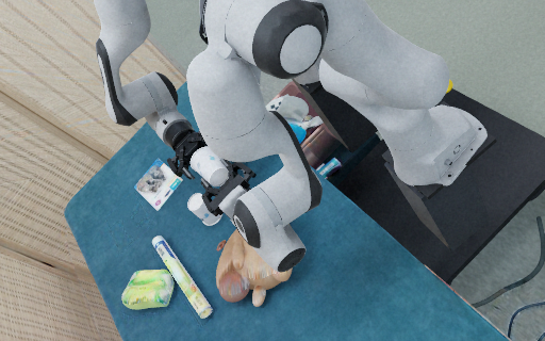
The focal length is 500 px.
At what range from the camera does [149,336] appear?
1345mm

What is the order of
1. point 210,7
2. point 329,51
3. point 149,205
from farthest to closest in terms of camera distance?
point 149,205, point 329,51, point 210,7

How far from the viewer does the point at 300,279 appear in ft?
3.958

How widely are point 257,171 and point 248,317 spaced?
0.418 meters

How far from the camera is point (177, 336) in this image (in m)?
1.302

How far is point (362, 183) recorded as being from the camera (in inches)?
75.22

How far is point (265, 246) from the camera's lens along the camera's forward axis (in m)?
0.958

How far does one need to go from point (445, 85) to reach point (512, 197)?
3.026ft

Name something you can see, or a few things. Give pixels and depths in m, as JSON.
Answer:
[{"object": "yellow-green rounded block", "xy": [135, 295], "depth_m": 1.361}]

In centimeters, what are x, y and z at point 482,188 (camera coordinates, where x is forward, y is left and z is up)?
(167.7, -70.8, -5.9)

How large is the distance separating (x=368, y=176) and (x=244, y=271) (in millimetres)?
859

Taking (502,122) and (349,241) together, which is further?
(502,122)

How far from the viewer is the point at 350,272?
1153 millimetres

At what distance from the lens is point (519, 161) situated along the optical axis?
5.442ft

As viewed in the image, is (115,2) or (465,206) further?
(465,206)

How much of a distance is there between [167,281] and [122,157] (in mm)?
597

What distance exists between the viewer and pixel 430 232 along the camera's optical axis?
1.691 metres

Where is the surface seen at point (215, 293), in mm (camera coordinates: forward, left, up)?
(1307, 150, -323)
